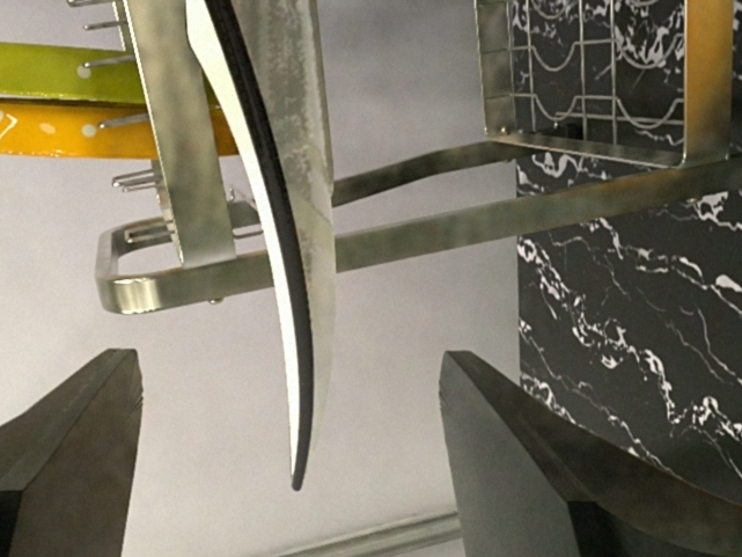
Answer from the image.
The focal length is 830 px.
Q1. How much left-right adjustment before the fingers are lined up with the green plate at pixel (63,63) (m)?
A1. Approximately 0.121 metres to the left.

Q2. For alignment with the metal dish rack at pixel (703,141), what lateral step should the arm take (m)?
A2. Best guess: 0.230 metres to the right.

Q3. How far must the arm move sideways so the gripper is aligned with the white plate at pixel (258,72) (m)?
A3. Probably 0.003 metres to the left.

